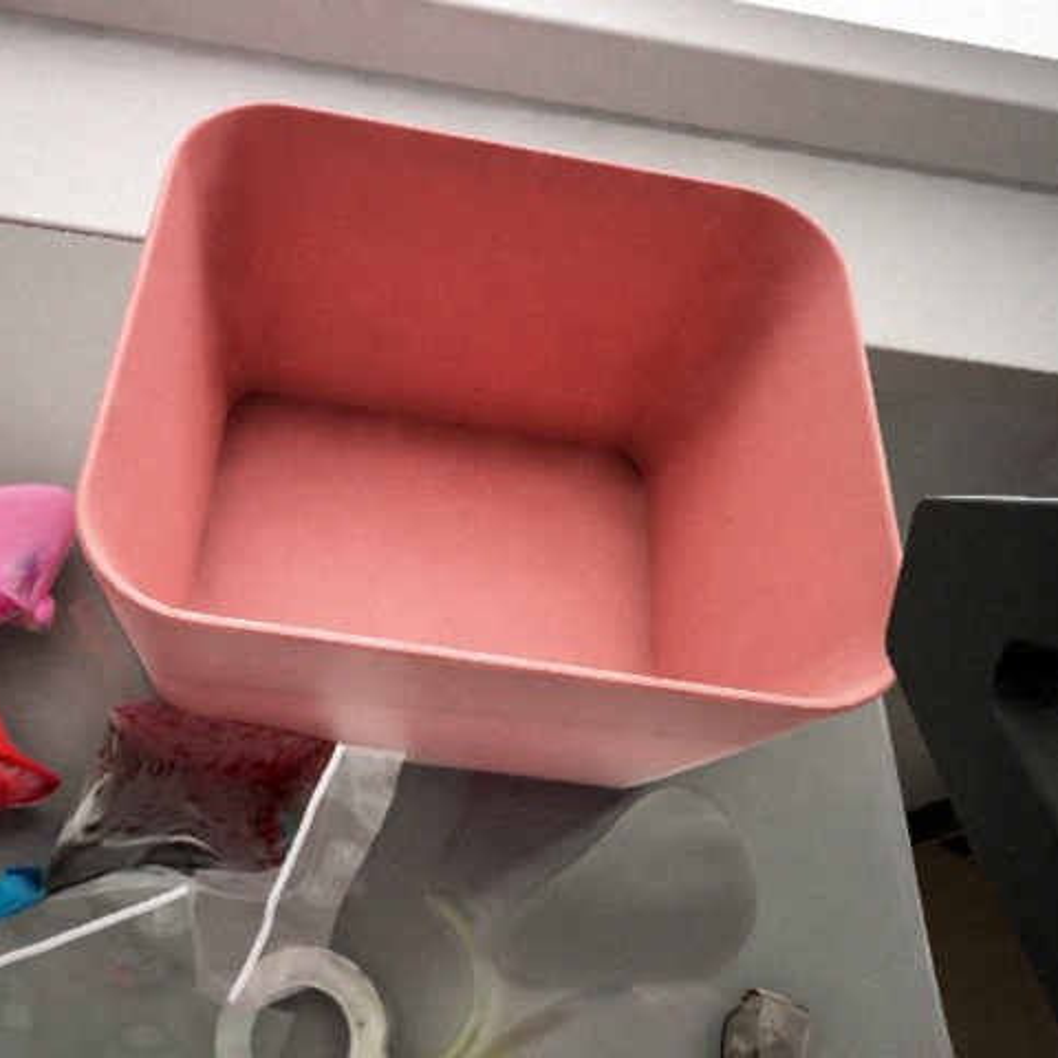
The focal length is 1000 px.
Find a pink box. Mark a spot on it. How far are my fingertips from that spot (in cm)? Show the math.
Where the fingertips would meet: at (366, 588), depth ≈ 8.4 cm
Pink box: at (684, 419), depth ≈ 31.6 cm
Forward = object depth - fingertip depth = 31.6 - 8.4 = 23.2 cm
Right of the fingertips ≈ 9.6 cm
Down from the fingertips ≈ -3.9 cm
Distance = sqrt(forward^2 + right^2 + down^2) = sqrt(23.2^2 + 9.6^2 + (-3.9)^2) = 25.4 cm
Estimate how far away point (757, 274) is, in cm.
27.4
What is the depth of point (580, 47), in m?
0.423
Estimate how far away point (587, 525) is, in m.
0.330
